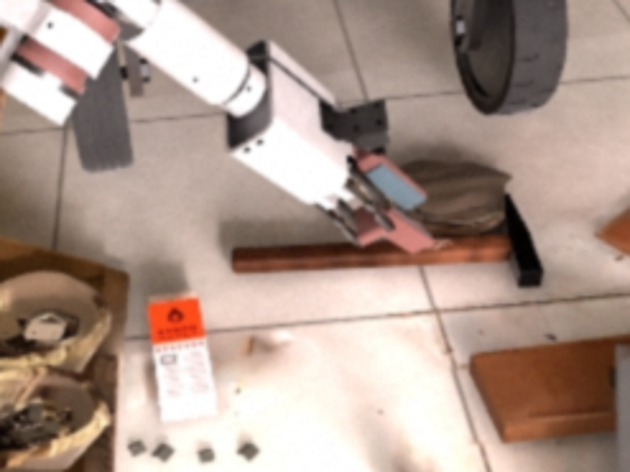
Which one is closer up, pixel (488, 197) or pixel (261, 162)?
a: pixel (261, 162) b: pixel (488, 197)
a
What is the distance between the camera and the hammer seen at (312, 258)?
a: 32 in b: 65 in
a
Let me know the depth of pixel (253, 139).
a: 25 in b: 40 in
a
